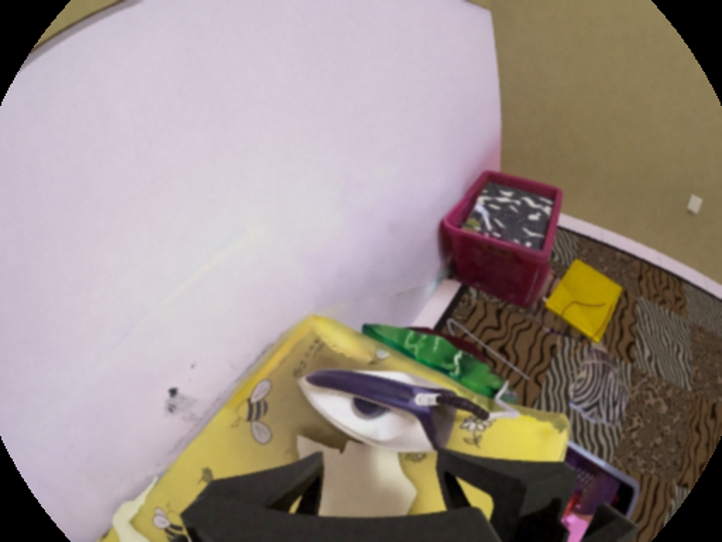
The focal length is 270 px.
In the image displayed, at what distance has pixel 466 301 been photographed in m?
1.076

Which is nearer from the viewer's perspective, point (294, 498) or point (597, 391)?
point (294, 498)

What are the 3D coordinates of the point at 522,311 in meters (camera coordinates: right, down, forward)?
(0.657, 0.163, 0.971)

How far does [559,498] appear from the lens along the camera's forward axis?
4.3cm

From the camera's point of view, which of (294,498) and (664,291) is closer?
(294,498)

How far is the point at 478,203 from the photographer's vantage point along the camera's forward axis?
41.83 inches

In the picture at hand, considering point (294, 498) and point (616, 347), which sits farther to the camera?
point (616, 347)

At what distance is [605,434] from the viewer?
1.748ft

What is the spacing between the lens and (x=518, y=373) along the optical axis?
2.640 ft

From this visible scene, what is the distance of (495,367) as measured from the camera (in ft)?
2.774

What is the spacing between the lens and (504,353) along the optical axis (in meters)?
0.873

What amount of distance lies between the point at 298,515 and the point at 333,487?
37.6 centimetres

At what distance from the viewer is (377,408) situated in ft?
1.066

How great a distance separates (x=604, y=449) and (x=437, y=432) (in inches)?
32.96

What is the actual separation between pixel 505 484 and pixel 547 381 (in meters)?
0.979

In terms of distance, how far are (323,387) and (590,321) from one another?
1.094 metres

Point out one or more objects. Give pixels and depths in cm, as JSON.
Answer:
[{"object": "yellow square slab", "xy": [595, 288], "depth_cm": 91.0}, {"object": "maroon laundry bin", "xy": [477, 257], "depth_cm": 96.8}, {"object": "laundry basket", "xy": [574, 448], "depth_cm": 41.4}]

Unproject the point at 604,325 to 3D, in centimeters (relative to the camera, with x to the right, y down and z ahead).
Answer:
(99.3, 22.2, 78.8)
